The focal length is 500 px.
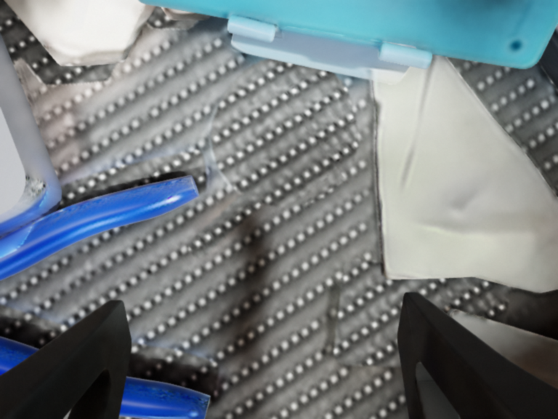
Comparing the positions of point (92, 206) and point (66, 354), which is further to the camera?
point (92, 206)

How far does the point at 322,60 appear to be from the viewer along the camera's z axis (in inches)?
6.69

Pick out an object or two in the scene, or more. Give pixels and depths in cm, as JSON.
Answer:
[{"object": "crumpled tissue", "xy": [484, 195], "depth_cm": 17.6}, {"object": "blue pliers", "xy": [70, 230], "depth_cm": 16.3}]

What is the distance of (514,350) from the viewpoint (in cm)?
17.1

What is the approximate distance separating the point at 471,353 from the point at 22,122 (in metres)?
0.151

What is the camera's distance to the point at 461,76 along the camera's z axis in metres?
0.182

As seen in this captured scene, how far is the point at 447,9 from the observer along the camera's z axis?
0.138 m

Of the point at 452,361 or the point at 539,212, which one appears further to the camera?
the point at 539,212

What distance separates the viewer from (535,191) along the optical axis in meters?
0.178

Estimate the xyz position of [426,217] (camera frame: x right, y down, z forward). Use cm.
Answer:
(5.2, 0.3, 17.7)

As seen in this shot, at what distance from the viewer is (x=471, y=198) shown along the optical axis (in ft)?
0.577

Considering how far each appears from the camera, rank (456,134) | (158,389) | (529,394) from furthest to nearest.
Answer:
(456,134), (158,389), (529,394)

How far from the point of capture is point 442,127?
180 millimetres

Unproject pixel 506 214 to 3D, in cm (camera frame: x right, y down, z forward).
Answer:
(7.9, 0.2, 17.5)

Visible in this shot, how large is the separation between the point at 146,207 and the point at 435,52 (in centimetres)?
10.2

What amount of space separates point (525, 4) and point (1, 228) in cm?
16.9

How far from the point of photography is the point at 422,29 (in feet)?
0.469

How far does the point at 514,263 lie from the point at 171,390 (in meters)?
0.122
